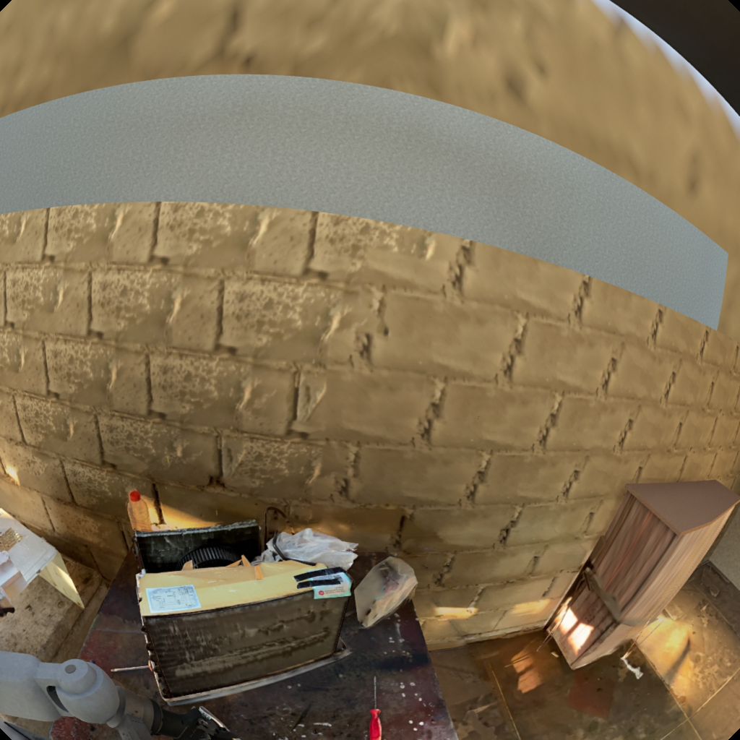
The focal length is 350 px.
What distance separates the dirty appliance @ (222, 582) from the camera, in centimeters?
51.5 centimeters
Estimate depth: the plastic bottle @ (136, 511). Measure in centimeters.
80.0 centimeters
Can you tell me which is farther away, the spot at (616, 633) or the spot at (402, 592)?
the spot at (616, 633)
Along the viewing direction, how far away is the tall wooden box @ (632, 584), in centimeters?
95.7 centimeters
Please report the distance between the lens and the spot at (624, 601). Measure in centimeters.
97.1 centimeters
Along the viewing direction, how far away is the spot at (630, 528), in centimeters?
105.8 centimeters
